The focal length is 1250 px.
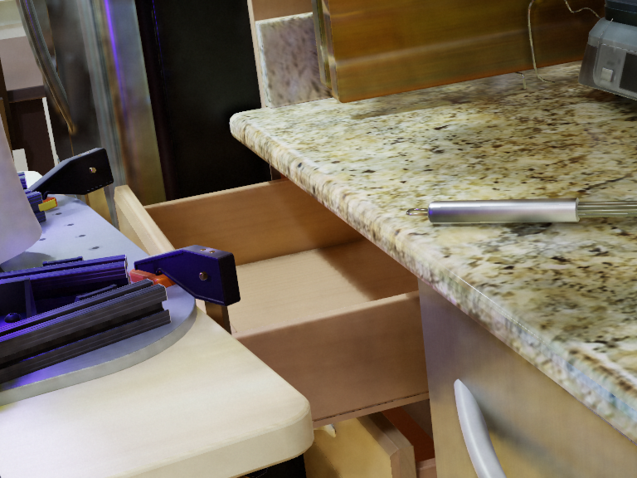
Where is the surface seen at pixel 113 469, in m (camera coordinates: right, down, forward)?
(-0.101, 0.114, 0.622)

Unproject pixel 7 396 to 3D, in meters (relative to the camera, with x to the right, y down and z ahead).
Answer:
(-0.175, 0.088, 0.710)

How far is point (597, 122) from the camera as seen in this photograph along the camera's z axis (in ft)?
4.041

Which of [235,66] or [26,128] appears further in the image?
[26,128]

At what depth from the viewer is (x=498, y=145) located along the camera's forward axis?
1.191 meters

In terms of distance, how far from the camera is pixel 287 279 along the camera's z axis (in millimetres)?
1404

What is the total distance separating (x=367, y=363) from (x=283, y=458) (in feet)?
1.352

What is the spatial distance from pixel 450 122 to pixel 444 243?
0.387 metres

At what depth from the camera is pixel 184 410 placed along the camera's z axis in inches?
26.64

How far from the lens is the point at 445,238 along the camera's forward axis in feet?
3.116

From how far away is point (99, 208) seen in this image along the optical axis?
3.654 ft

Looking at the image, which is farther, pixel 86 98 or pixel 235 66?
pixel 86 98

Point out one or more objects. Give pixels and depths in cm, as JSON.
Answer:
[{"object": "silver handled utensil", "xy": [493, 213], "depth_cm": 95.6}]

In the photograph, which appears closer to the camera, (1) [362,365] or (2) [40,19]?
(1) [362,365]

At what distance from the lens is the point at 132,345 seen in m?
0.751

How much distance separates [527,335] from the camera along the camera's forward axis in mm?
774

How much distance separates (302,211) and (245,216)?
0.224ft

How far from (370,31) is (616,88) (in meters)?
0.273
